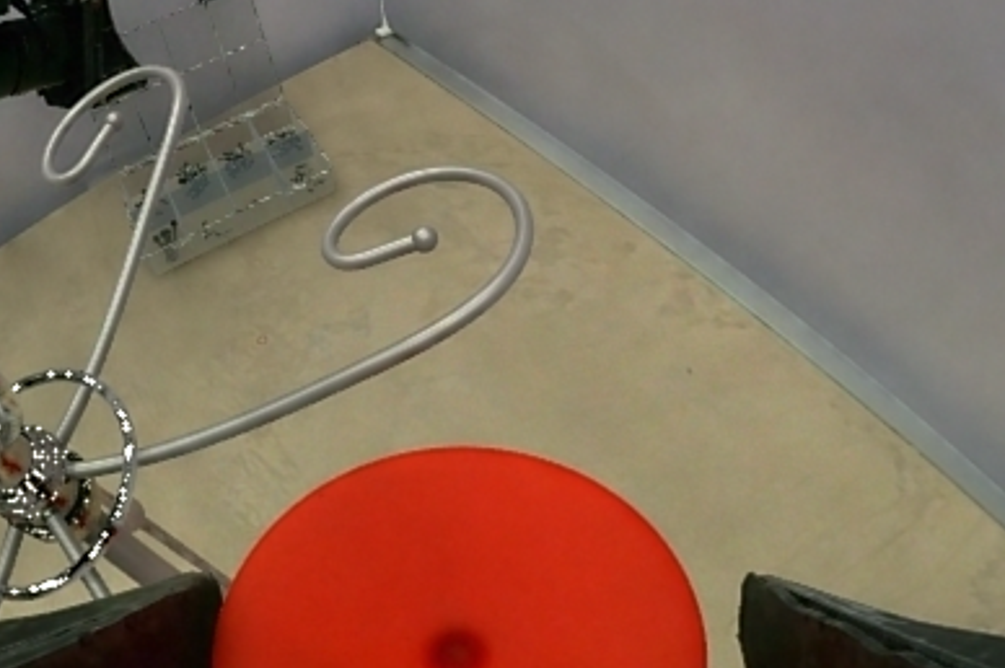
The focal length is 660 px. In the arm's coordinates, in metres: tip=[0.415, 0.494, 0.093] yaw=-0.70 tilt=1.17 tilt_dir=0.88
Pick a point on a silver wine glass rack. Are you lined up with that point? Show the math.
Silver wine glass rack: at (34, 482)
Spot straight below the gripper: (477, 589)
Error right in the image ≈ -0.091 m
Error up in the image ≈ 0.013 m
Image right, in the arm's axes = (cos(yaw), sin(yaw)) = (cos(-0.70), sin(-0.70)) = (0.765, -0.644)
Image up, in the arm's axes = (-sin(yaw), cos(yaw)) = (0.644, 0.765)
Move = error right * image right + error up * image up = -0.091 * (0.765, -0.644) + 0.013 * (0.644, 0.765) = (-0.061, 0.069) m
Target = tip + move = (0.415, 0.494) + (-0.061, 0.069) = (0.354, 0.563) m
Length of the move = sqrt((-0.061)^2 + 0.069^2) = 0.092 m
Lined up (within 0.02 m)? 0.092 >= 0.02, so no
